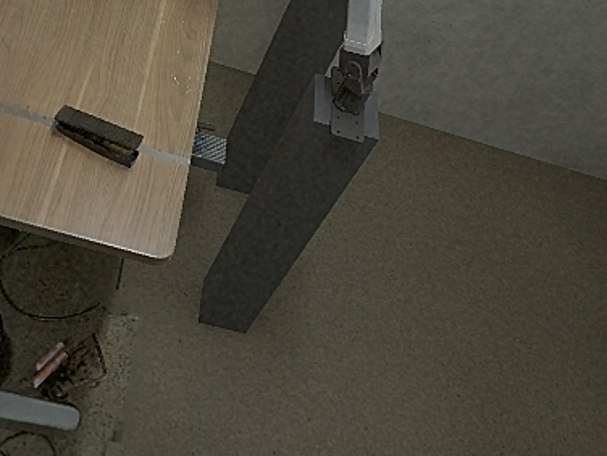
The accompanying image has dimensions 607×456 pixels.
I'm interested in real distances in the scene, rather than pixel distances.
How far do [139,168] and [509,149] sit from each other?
210.6 centimetres

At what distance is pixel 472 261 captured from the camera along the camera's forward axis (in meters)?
2.797

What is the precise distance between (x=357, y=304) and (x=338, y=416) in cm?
37.8

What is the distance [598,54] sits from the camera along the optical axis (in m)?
2.822

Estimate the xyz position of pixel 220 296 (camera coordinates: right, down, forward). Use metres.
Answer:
(-0.222, 0.182, 2.151)

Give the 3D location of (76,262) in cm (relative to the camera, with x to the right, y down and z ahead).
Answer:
(-63.7, 9.8, 222.3)

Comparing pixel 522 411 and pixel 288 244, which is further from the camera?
pixel 522 411

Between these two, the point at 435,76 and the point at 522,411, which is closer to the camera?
the point at 522,411

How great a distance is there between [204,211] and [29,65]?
111.5cm

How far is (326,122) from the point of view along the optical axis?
162.9 cm

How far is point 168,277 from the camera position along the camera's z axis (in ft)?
7.584

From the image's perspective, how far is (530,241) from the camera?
116.30 inches

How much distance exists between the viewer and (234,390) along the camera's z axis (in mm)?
2194

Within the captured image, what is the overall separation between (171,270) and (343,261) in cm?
56.6

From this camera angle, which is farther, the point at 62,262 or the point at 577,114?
the point at 577,114

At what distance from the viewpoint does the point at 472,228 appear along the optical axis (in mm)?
2885

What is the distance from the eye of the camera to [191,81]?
1551mm
